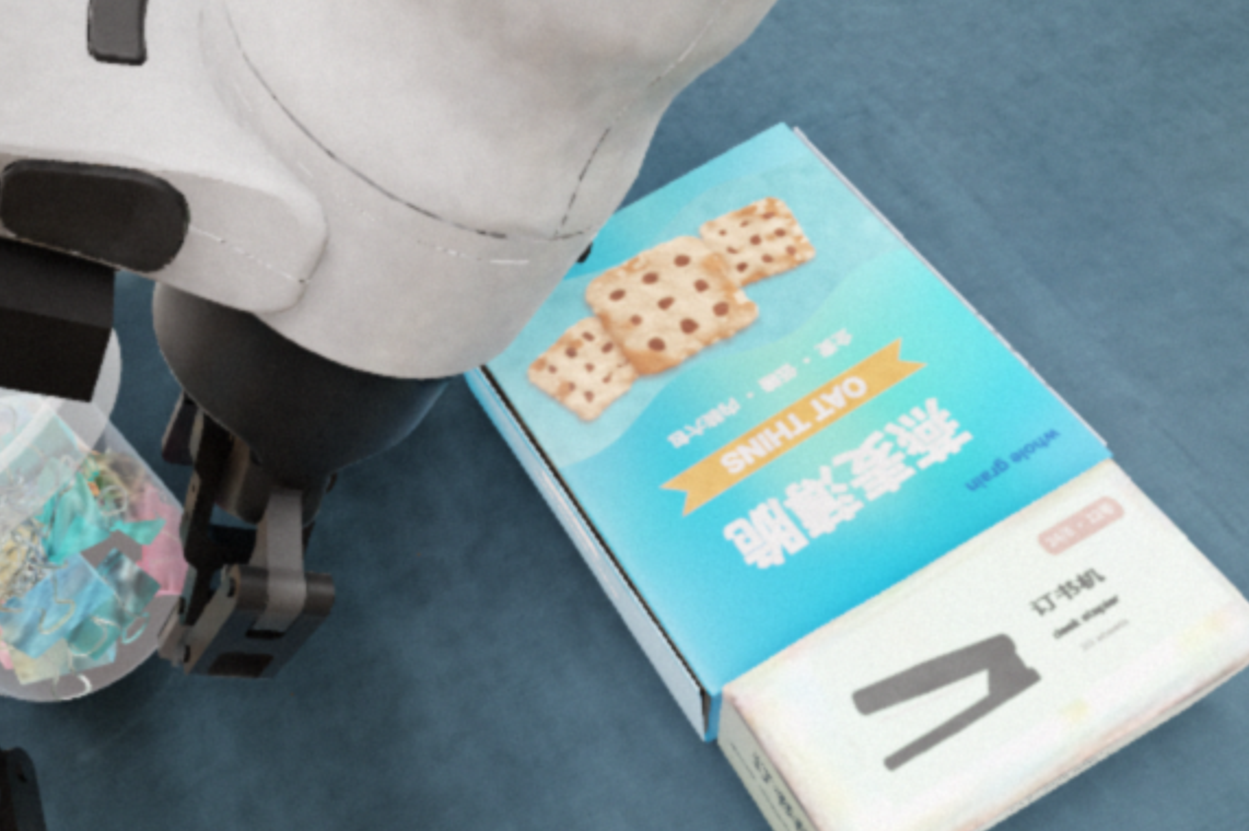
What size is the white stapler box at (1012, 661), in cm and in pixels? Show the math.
Real size: about 13.3 cm
Edges: (763, 813), (1198, 549)
Apparent size = sqrt((1198 - 763)^2 + (813 - 549)^2) = 509 px
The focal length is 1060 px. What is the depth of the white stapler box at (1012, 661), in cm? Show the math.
Distance from the camera = focal length * real size / apparent size = 1060 * 13.3 / 509 = 27.7 cm
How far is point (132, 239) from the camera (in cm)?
19.6
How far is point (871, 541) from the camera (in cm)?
29.5
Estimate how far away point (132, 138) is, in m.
0.182
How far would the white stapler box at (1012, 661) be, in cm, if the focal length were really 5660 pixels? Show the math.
Distance from the camera = focal length * real size / apparent size = 5660 * 13.3 / 509 = 147.9 cm
